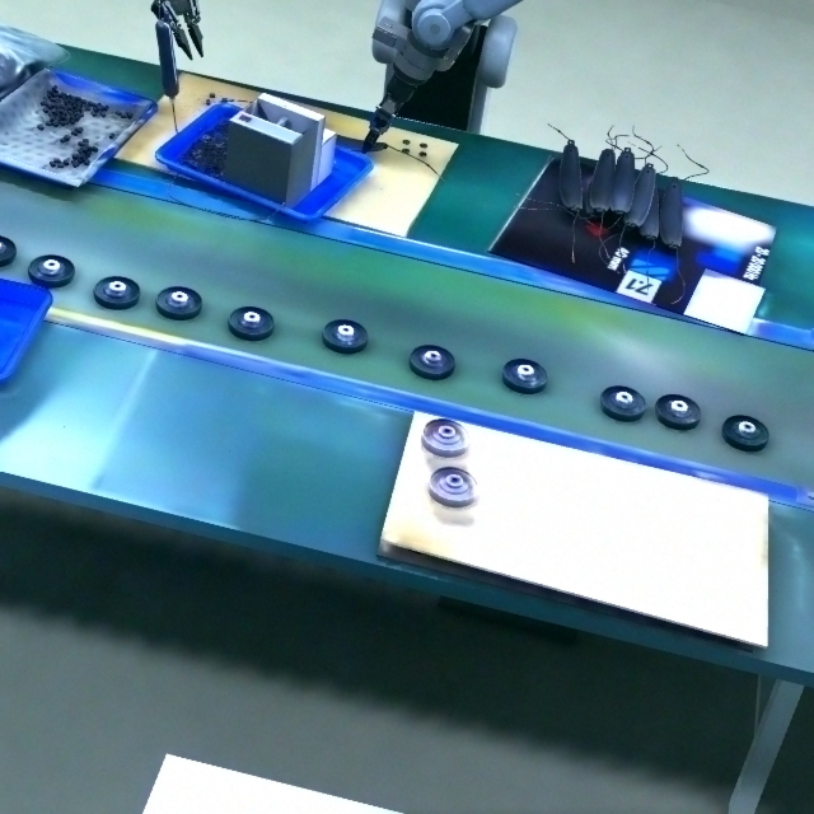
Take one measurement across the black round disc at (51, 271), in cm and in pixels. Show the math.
Physical size ≈ 7.5 cm
Edges: (27, 271), (75, 271)
Size in pixels = 75 − 27 = 48 px
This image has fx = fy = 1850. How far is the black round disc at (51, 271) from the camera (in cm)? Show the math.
Distance = focal length × physical size ÷ size in pixels = 1850 × 7.5 ÷ 48 = 289.1 cm
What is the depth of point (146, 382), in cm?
284.5
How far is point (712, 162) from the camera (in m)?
5.109
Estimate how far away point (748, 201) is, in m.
3.499
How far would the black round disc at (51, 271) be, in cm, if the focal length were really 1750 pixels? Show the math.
Distance = focal length × physical size ÷ size in pixels = 1750 × 7.5 ÷ 48 = 273.4 cm
